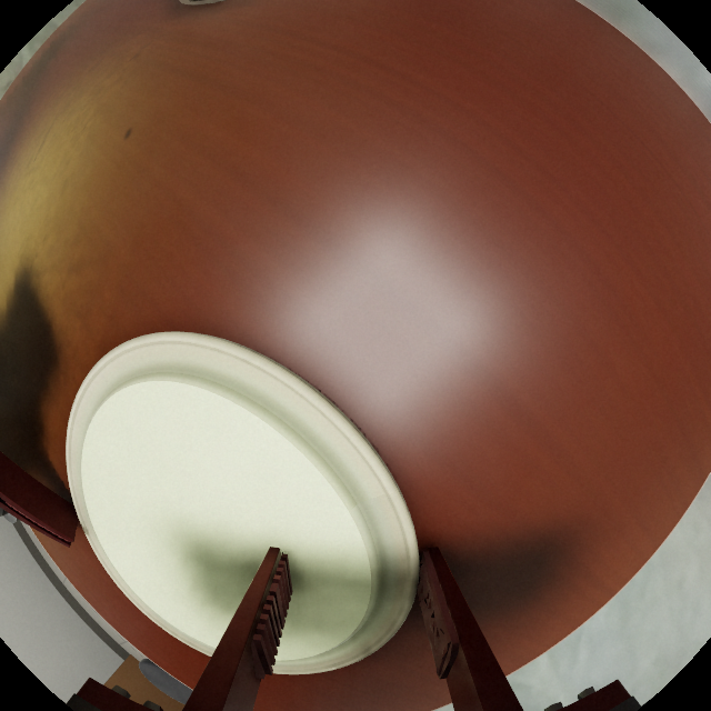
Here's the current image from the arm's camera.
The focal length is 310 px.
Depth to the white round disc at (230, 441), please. 9.4 centimetres
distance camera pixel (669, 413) 8.5 centimetres
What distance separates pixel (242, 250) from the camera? 9.9 centimetres
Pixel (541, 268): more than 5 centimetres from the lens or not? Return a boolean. true
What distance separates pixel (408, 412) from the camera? 9.6 centimetres
